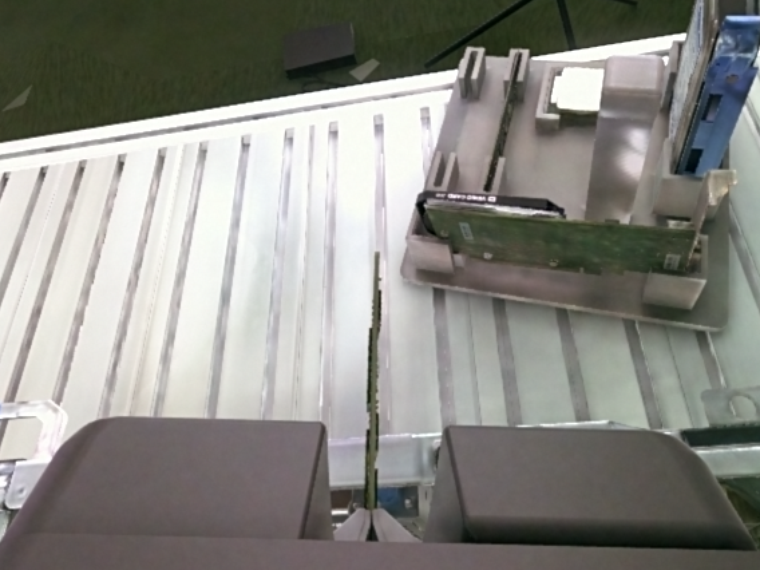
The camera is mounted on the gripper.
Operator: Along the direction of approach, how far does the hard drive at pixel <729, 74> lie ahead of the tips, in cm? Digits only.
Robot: 22.5
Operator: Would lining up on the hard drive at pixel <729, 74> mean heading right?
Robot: Yes.
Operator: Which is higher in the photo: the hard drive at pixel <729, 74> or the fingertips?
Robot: The hard drive at pixel <729, 74>.
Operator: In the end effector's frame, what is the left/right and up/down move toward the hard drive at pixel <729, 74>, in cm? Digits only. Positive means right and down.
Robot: (18.5, -6.1)
